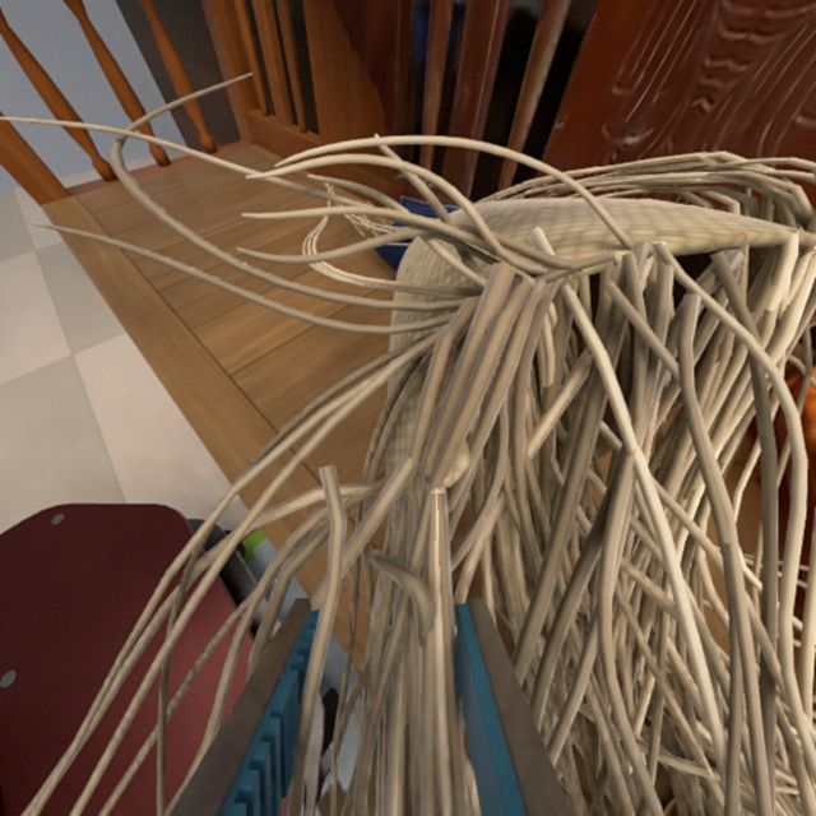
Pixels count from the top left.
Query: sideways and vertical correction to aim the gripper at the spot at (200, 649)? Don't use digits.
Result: twenty-one centimetres to the left, nineteen centimetres down
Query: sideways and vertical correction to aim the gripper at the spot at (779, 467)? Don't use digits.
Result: seventeen centimetres to the right, four centimetres up
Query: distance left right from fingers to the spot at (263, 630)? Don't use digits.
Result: four centimetres to the left
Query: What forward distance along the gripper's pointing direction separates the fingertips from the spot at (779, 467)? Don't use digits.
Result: five centimetres
